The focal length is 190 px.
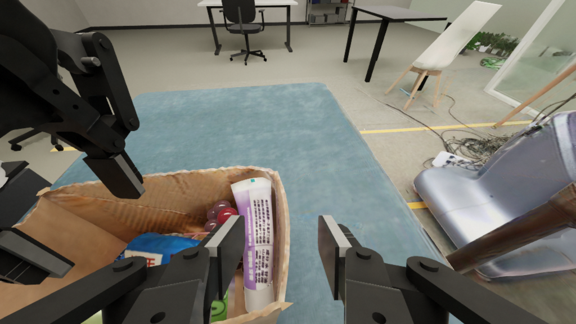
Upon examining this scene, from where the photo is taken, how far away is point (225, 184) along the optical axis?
224 mm

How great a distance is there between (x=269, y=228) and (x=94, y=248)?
0.21 m

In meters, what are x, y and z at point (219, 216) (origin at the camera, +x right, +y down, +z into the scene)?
(-0.078, 0.062, 0.212)

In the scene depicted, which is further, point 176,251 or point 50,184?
point 50,184

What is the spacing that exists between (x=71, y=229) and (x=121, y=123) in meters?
0.17

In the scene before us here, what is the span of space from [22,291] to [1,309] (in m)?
0.01

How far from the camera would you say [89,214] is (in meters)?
0.22

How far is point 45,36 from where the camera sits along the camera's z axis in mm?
89

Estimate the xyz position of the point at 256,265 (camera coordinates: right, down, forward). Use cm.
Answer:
(-3.5, 11.6, 20.8)

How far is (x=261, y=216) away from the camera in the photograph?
21.8 centimetres

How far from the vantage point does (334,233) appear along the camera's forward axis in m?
0.08

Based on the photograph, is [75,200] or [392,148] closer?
[75,200]

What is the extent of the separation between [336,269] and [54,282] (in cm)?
28.3

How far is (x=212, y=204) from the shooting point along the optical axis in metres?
0.24

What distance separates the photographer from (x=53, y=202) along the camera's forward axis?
0.19 metres

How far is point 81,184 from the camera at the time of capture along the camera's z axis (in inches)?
7.62
